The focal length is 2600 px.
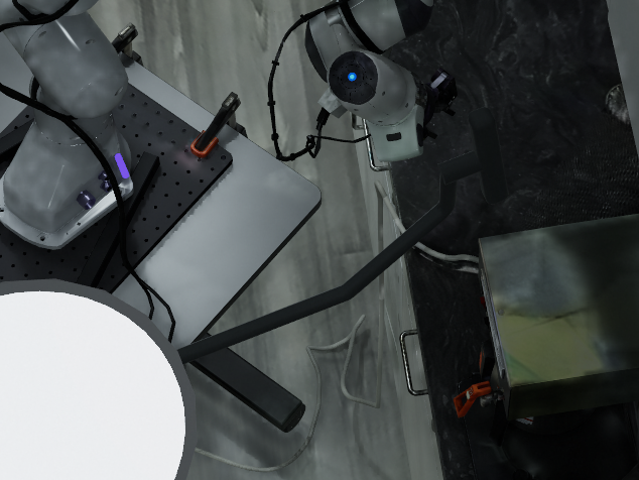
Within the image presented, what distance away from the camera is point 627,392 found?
10.938 ft

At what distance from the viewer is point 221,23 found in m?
5.026

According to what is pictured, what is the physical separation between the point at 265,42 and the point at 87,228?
1.275 metres

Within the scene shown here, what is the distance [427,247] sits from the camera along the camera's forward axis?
3840mm

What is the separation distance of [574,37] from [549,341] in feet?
2.825

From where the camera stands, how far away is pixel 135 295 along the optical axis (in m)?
3.799

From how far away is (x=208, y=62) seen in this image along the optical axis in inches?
196.30

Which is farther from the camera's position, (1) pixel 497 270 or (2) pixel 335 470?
(2) pixel 335 470

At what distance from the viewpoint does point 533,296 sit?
331.7 cm

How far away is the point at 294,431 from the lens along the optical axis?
462.0 cm

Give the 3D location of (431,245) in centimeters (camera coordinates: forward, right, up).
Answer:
(385.5, 16.7, -0.8)

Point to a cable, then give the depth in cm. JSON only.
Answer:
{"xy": [358, 323], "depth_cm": 465.6}

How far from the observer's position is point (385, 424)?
4622mm

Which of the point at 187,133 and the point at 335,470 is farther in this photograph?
the point at 335,470

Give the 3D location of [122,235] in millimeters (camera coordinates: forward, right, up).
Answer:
(3739, -284, 7)

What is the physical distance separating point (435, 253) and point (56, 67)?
2.212ft

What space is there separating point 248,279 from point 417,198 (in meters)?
0.292
